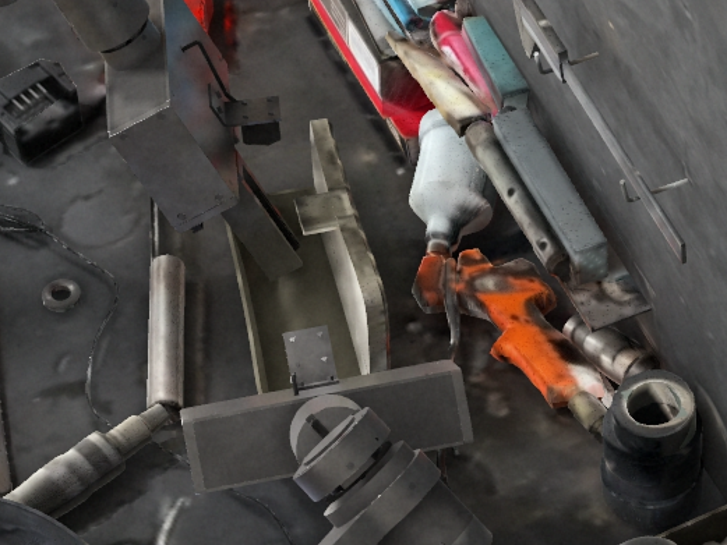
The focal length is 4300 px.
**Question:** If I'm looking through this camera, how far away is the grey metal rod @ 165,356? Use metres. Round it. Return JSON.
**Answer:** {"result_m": 2.7}

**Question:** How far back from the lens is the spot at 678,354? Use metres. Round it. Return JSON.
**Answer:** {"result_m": 2.6}

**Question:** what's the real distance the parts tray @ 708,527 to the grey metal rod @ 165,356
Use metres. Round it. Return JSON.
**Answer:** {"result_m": 0.4}

